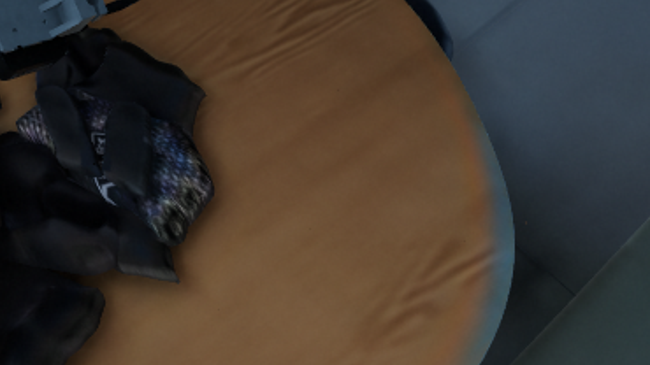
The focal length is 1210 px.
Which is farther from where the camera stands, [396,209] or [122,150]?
[396,209]

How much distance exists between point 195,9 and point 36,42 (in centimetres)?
23.5

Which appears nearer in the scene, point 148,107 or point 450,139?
point 148,107

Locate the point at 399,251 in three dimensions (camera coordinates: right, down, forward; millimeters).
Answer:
(52, 48, 839)

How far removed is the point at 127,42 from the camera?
0.862 meters

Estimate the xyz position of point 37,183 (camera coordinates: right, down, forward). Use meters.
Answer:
(-0.183, 0.000, 0.763)

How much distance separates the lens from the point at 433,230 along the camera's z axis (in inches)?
33.66

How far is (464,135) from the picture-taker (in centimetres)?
90.8

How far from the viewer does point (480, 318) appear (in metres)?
0.825

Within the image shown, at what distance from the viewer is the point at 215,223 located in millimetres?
816

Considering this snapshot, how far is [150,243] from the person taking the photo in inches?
30.60

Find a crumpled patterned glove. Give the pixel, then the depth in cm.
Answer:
(162, 167), 80.0 cm

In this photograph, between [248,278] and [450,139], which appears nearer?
[248,278]

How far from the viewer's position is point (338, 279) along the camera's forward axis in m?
0.815

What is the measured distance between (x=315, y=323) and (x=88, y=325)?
151 millimetres

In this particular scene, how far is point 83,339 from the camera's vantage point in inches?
28.74

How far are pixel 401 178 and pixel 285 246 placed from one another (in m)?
0.109

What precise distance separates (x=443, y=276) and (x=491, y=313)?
0.041m
